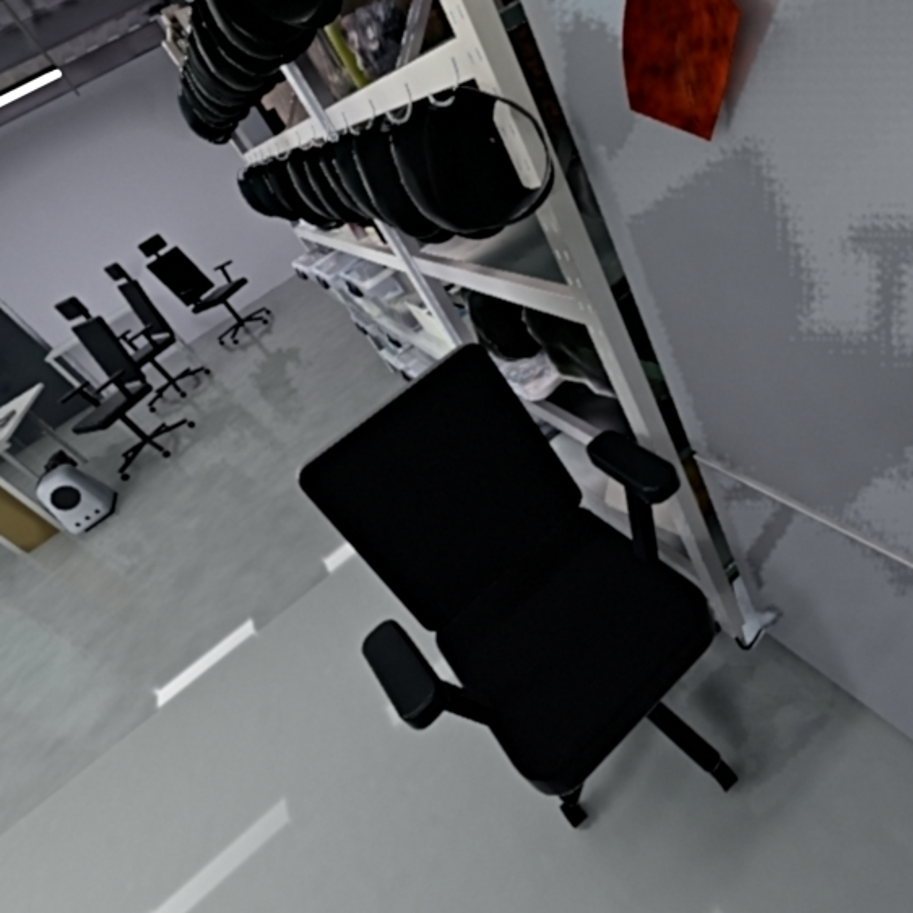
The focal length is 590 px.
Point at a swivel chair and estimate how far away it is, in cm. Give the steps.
Pixel: (467, 449)
Edge pixels: (442, 357), (597, 768)
Size in pixels = sqrt((597 - 442)**2 + (768 - 357)**2) = 439 px
Physical size ~ 79.2 cm
Distance from the camera = focal length * physical size / size in pixels = 590 * 79.2 / 439 = 106.4 cm
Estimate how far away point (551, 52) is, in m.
0.744
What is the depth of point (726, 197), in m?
0.662
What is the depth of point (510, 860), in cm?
136.8
